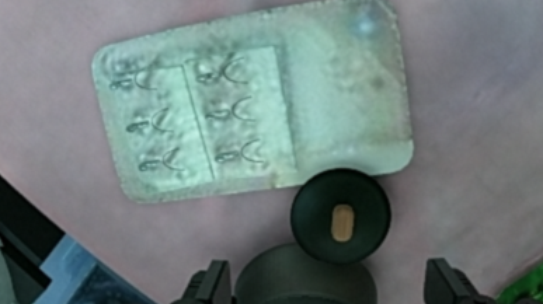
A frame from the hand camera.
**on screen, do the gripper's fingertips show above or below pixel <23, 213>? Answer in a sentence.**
In the shot, the gripper's fingertips are below pixel <23, 213>.

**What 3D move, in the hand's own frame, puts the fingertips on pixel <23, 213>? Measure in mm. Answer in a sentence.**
It's 242 millimetres to the left, 19 millimetres down and 119 millimetres forward in the gripper's frame.

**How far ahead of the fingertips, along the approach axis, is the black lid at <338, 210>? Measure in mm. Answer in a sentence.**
Along the tool axis, the black lid at <338, 210> sits beyond the tool tip by 55 millimetres.

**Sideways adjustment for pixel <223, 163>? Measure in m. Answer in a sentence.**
The left/right gap between the gripper fingers and pixel <223, 163> measures 0.057 metres to the left.

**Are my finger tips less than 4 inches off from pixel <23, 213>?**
no

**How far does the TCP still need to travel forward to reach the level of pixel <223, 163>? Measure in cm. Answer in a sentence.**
Only counting the approach direction, pixel <223, 163> is forward of the fingertip plane by 7.2 centimetres.

